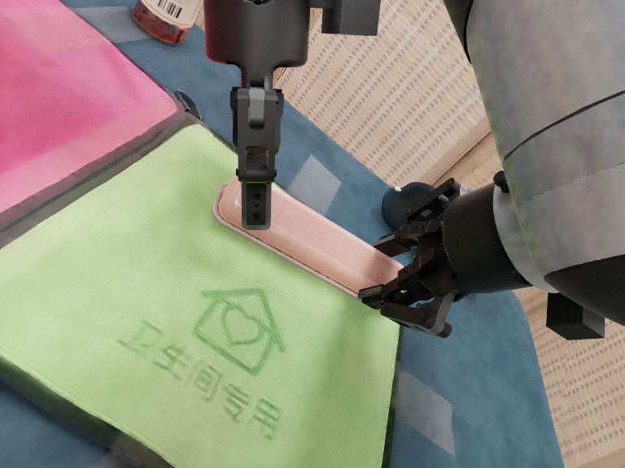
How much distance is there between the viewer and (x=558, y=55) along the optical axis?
0.132 meters

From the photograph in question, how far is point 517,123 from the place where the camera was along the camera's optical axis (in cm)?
15.0

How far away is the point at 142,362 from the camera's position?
251 mm

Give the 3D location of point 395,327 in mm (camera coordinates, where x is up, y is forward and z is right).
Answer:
(-93, 429, 83)

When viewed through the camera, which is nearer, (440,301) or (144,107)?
(440,301)

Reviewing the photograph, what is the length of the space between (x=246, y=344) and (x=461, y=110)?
2.534 feet

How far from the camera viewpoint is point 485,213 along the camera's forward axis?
0.272 meters

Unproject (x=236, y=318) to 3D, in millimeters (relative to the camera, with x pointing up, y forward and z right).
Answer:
(-61, 314, -55)

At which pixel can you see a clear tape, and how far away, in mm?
(437, 410), 393 mm

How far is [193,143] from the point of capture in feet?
1.364

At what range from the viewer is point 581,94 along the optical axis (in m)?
0.128

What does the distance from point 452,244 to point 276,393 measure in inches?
6.18

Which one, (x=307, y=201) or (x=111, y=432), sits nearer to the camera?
(x=111, y=432)

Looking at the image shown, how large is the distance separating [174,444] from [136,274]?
0.110 m

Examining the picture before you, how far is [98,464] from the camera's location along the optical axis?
0.691 feet

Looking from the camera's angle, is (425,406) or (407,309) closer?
(407,309)

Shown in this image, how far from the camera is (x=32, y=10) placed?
391mm

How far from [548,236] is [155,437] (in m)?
0.213
